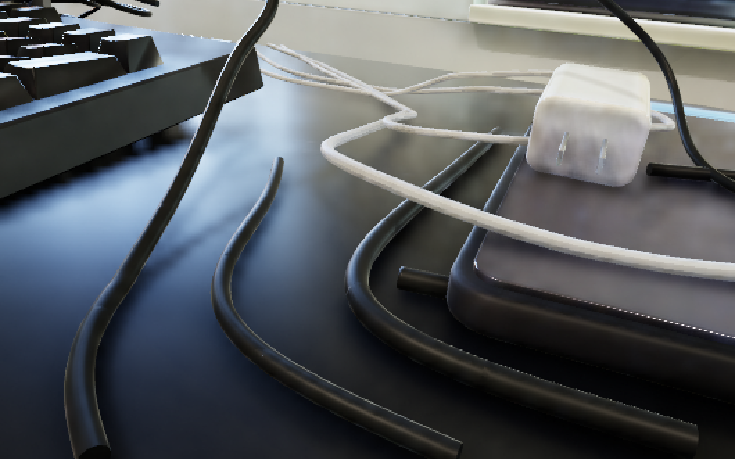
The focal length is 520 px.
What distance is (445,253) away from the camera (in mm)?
153

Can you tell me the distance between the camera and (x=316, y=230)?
16.0 cm

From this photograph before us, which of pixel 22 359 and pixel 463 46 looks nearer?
pixel 22 359

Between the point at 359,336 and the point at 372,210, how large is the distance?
69mm

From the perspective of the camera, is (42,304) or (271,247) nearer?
(42,304)

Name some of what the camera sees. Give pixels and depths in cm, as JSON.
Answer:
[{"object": "white power adapter", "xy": [588, 136], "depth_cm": 17.1}, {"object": "dark cable", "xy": [79, 379], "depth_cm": 9.0}, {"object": "dark tablet", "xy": [723, 344], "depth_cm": 10.2}, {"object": "black cable", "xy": [580, 404], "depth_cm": 9.2}]

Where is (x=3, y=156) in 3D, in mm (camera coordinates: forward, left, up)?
(152, 104, 21)

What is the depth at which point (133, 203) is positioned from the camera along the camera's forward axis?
0.550 feet

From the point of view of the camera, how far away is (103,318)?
107 mm

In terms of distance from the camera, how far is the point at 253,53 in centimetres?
25.0

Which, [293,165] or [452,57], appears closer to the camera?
[293,165]

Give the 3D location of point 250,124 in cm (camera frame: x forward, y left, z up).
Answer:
(26.2, 5.8, 5.3)

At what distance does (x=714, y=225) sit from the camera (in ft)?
0.502

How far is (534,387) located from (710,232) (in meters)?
0.091

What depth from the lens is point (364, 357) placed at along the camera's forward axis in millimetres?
109

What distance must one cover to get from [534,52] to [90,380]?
1.802 feet

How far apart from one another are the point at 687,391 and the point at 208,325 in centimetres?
10.1

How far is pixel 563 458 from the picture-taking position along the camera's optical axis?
8.9 cm
